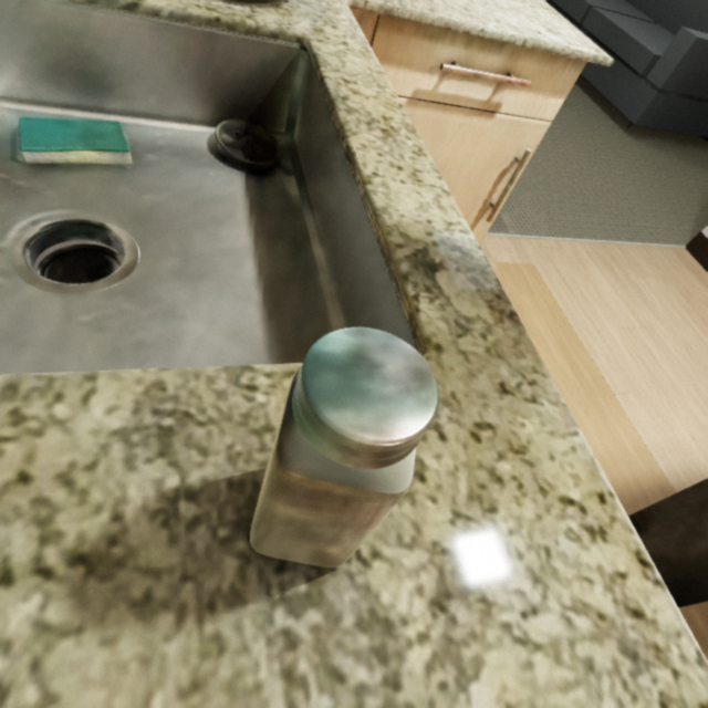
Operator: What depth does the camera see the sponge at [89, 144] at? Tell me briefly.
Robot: Maybe 542 mm.
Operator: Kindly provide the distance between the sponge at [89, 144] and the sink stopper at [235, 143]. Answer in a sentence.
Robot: The distance is about 180 mm.
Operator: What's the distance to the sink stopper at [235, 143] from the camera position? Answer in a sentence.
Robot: It's roughly 635 mm from the lens.
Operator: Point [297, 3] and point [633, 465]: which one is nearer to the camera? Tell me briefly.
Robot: Should be point [297, 3].
